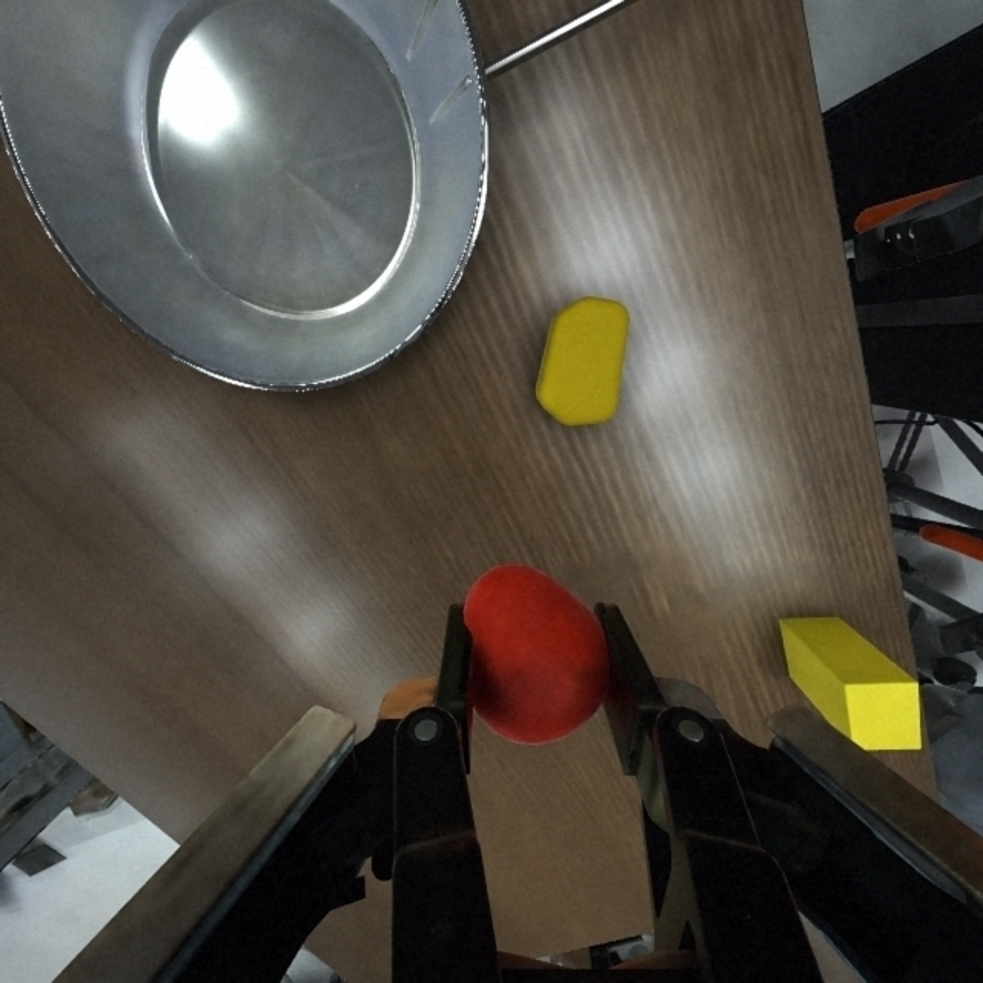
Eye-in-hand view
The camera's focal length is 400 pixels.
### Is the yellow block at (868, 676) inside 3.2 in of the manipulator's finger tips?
Nope

